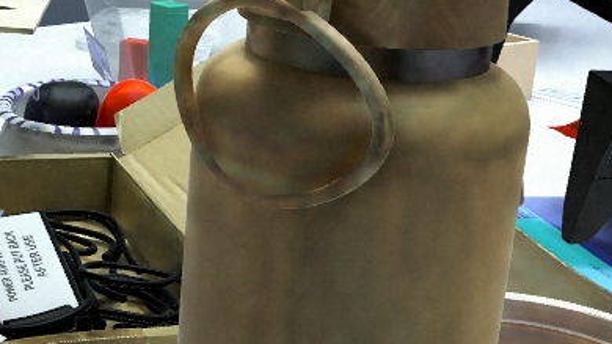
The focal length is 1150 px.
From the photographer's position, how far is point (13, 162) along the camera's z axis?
708 mm

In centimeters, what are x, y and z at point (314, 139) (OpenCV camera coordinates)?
(0.2, -0.8, 27.3)

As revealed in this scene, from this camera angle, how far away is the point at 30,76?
1.110 m

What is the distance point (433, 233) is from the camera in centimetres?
28.1

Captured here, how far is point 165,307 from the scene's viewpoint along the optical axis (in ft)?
1.974

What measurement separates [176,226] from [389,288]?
1.172 ft

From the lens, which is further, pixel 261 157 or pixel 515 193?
pixel 515 193

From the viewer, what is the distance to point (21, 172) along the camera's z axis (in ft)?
2.335

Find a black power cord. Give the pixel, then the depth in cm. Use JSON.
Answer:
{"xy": [88, 299], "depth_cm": 53.8}

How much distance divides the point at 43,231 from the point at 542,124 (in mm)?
630

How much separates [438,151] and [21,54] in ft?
3.246

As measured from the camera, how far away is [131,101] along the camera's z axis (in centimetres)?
84.7

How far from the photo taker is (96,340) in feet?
1.584

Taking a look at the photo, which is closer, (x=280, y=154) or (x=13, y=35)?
(x=280, y=154)

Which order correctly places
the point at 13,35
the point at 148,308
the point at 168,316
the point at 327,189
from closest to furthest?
1. the point at 327,189
2. the point at 168,316
3. the point at 148,308
4. the point at 13,35

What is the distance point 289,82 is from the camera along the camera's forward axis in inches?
10.99

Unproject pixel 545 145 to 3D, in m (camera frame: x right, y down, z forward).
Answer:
(0.214, -0.024, 1.042)

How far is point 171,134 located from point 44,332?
0.775 ft
